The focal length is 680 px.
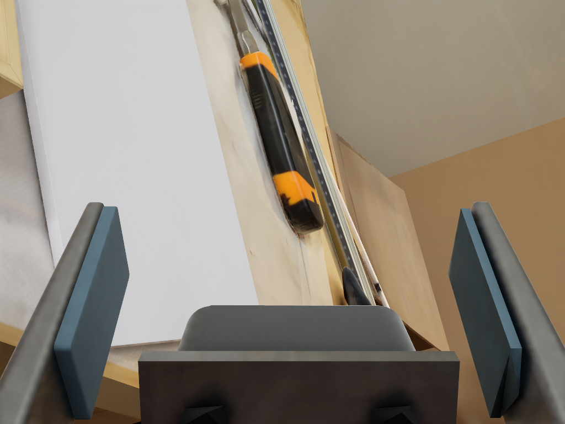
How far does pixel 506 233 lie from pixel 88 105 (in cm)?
183.8

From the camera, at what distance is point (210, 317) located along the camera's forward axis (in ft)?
0.23

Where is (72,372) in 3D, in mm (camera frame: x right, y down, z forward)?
(-39, 29, 124)

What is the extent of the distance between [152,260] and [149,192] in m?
0.03

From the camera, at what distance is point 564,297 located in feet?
5.95

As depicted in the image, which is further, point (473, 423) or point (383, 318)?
point (473, 423)

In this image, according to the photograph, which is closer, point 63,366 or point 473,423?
point 63,366

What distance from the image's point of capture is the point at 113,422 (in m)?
0.63

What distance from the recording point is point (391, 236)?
0.94 metres

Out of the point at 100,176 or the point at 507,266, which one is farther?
the point at 100,176

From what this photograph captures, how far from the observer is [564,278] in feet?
6.02

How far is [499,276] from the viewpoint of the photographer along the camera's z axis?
0.14m

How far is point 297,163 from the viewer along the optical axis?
0.49 metres

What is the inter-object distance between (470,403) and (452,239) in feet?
1.56

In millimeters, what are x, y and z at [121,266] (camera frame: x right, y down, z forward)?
(-38, 13, 158)

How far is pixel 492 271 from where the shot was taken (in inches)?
5.38

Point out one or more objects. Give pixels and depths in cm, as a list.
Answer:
- black utility knife (269,110): 49.0 cm
- aluminium ruler (332,202): 57.3 cm

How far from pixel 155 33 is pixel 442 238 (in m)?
1.77
